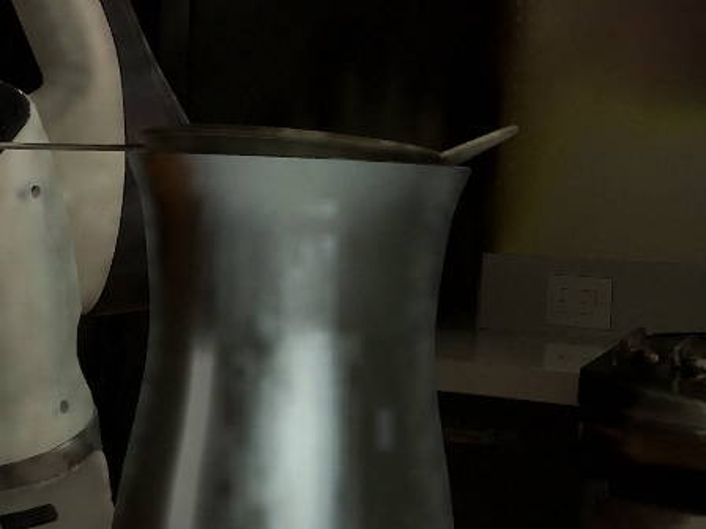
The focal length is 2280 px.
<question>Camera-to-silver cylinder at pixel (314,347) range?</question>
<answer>Approximately 501 millimetres</answer>
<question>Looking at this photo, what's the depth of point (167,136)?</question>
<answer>Approximately 507 millimetres</answer>
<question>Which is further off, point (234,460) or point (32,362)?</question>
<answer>Point (32,362)</answer>
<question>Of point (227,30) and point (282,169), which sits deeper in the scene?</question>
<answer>Point (227,30)</answer>
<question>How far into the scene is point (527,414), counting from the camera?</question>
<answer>Approximately 2470 millimetres</answer>
